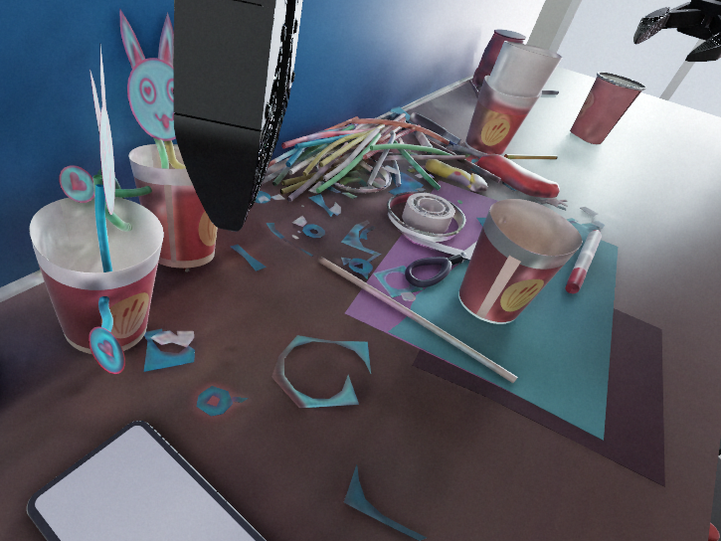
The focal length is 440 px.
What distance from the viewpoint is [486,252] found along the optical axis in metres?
0.369

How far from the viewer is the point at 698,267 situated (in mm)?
557

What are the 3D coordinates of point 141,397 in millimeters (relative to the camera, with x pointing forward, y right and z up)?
(264, -148, -86)

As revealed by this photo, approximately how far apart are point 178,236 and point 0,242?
126 mm

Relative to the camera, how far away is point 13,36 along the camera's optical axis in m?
0.248

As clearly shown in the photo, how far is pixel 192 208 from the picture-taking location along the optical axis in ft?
1.078

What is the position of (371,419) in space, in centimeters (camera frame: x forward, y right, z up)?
(29.5, 0.4, -10.6)

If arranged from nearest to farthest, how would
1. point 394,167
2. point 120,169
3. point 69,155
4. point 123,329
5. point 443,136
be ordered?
point 123,329
point 69,155
point 120,169
point 394,167
point 443,136

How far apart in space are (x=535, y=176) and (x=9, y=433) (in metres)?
0.609

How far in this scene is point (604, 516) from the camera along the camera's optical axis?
0.926 ft

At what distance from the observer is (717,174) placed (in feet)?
2.635

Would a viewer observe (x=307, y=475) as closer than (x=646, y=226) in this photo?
Yes

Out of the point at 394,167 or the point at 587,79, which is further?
the point at 587,79

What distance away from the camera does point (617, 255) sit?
538 mm

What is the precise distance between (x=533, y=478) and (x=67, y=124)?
40.2 centimetres

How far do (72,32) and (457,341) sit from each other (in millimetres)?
352

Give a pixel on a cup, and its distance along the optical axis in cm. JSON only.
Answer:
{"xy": [95, 292], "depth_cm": 23.3}

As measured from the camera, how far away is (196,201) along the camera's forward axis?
32.8cm
